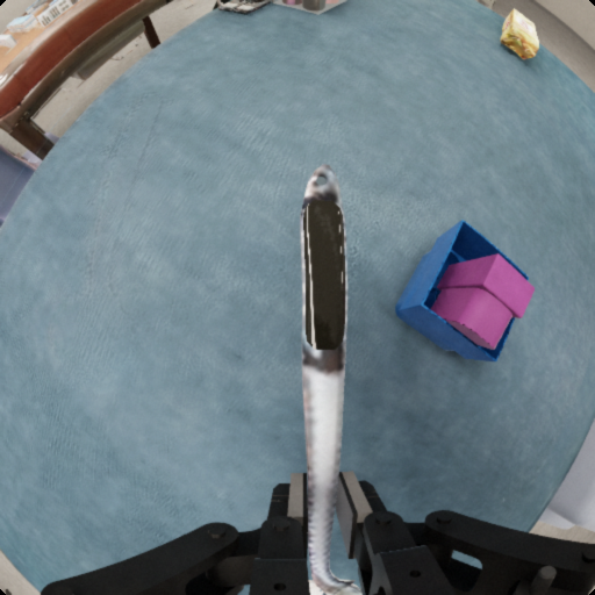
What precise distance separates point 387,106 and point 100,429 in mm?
392

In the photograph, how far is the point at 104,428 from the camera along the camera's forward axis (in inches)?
7.27

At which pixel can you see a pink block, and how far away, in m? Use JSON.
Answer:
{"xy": [479, 289], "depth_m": 0.122}

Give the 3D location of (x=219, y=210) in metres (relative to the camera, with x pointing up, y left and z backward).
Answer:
(0.067, 0.061, -0.209)

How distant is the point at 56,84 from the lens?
43.2 centimetres

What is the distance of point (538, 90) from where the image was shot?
24.5 centimetres

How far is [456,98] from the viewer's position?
0.231 metres

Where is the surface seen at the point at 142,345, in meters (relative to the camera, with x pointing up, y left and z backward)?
(-0.037, 0.118, -0.195)

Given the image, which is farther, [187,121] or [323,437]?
[187,121]

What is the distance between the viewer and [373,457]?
0.605 ft

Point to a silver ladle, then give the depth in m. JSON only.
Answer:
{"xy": [328, 241], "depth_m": 0.115}

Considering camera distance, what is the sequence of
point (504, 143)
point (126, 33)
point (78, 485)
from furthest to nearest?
point (126, 33) > point (504, 143) > point (78, 485)

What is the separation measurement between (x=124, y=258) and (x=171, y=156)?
99 millimetres

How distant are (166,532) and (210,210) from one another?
0.914ft

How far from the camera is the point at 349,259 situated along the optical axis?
0.670 ft

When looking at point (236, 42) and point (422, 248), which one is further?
point (236, 42)

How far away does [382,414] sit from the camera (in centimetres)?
18.9

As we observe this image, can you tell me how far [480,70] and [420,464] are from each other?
0.464 metres

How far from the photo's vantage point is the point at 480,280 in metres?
0.121
